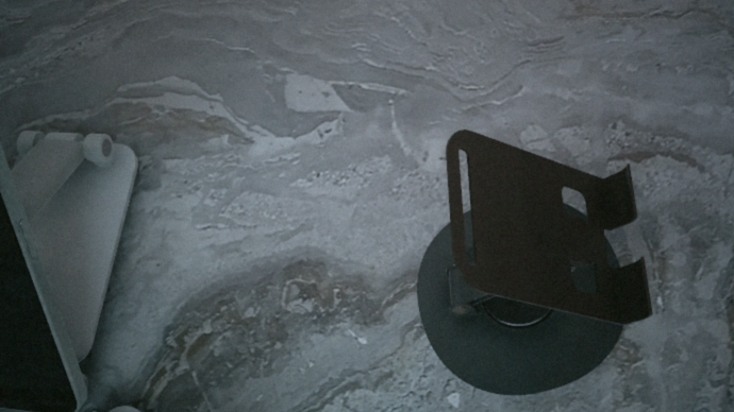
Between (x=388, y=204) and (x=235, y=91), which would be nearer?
(x=388, y=204)

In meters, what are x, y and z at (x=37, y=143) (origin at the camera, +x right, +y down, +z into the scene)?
(-0.154, -0.029, 0.434)

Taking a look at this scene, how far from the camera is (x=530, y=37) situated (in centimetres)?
43.3

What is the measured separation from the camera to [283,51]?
18.04 inches

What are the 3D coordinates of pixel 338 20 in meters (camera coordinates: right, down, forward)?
(-0.014, -0.092, 0.459)

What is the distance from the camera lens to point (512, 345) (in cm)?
37.8

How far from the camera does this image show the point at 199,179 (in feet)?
1.44

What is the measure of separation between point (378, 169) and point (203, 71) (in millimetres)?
108

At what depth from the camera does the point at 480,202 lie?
0.30 meters

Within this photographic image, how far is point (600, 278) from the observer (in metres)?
0.33

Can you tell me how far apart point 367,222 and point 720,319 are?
0.15 metres

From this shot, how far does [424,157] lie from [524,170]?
0.10 meters

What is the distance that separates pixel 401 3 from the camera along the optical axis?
0.46 metres

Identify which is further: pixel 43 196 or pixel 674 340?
pixel 43 196

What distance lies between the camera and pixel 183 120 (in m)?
0.46

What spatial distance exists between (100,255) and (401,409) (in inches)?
6.13

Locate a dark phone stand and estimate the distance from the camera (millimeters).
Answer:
(535, 268), 311 millimeters

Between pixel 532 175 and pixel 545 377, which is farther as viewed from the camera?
pixel 545 377
